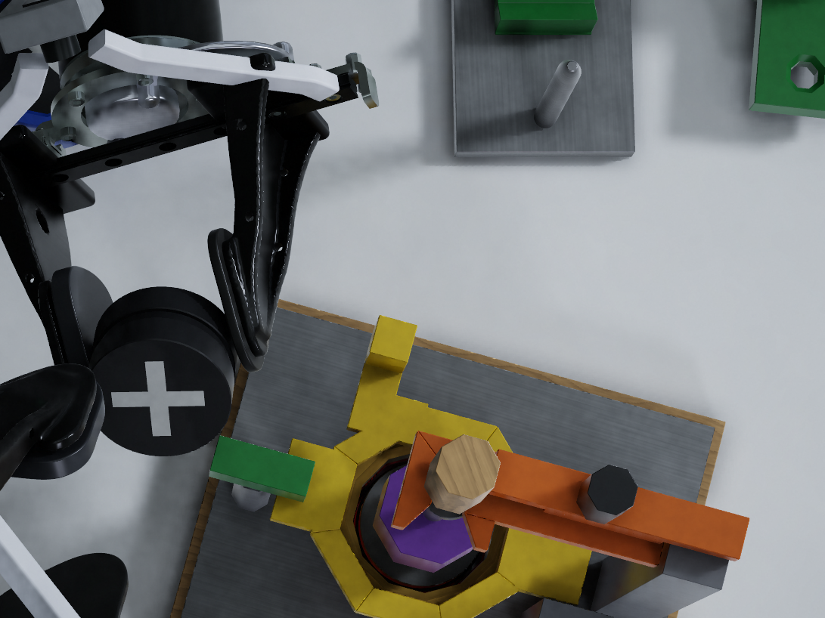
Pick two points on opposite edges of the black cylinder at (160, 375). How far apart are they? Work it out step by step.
True size ≈ 5.6 cm
Edges: (151, 455), (171, 287)
Size in the image = √((171 − 151)² + (455 − 287)²) = 169 px
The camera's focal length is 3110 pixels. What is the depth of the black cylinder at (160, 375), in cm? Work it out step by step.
Depth = focal length × true size / size in the image = 3110 × 5.6 / 169 = 103.1 cm
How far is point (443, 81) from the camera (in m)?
1.221
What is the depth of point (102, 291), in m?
1.050
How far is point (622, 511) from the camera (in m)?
0.970
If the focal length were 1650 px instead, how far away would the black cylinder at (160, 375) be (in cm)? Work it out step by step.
Depth = focal length × true size / size in the image = 1650 × 5.6 / 169 = 54.7 cm
